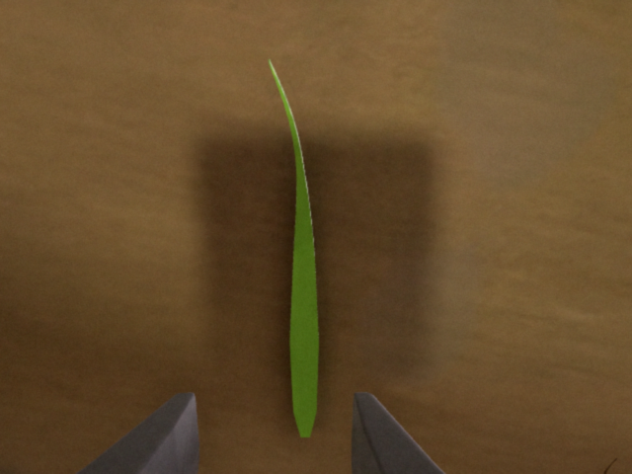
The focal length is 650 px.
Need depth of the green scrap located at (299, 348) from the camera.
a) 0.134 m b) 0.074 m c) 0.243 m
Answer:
a
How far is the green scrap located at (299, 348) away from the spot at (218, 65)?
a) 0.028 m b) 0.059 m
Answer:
b
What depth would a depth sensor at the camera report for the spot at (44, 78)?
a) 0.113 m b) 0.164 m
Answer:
a
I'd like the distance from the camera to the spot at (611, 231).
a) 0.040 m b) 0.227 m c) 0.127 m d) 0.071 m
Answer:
c
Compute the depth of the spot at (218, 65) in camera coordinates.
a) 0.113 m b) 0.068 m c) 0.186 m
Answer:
a
